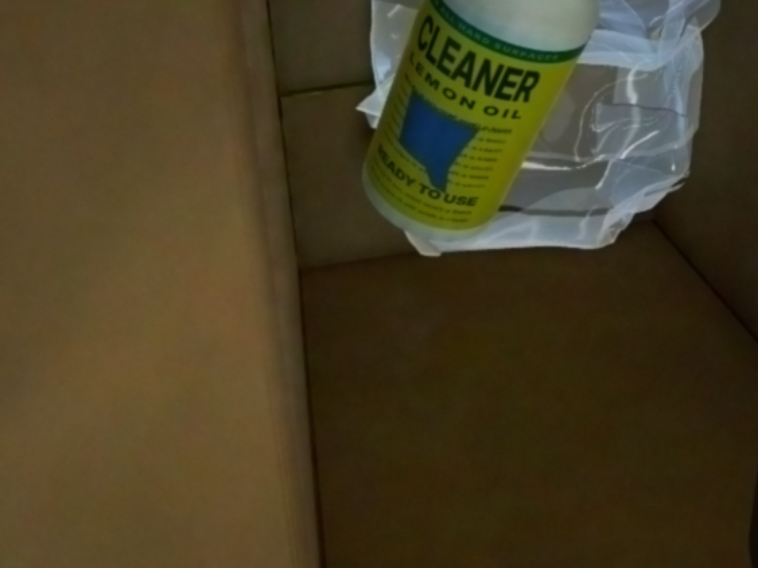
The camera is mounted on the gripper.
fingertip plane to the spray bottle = 22 cm
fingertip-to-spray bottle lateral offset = Right by 6 cm
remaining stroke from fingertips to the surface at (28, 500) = 4 cm
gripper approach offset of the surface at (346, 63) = 34 cm
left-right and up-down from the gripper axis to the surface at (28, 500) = Left by 6 cm; down by 4 cm
